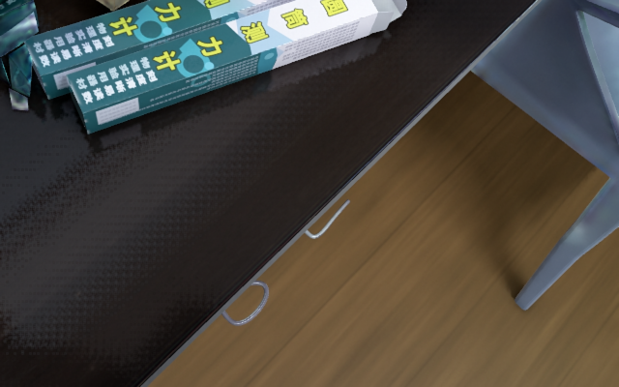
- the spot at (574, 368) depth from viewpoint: 49.9 inches
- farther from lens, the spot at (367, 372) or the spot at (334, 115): the spot at (367, 372)
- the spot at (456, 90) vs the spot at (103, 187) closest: the spot at (103, 187)
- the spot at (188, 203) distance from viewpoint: 18.8 inches
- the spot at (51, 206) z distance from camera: 18.2 inches
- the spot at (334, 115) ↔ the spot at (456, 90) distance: 38.1 inches
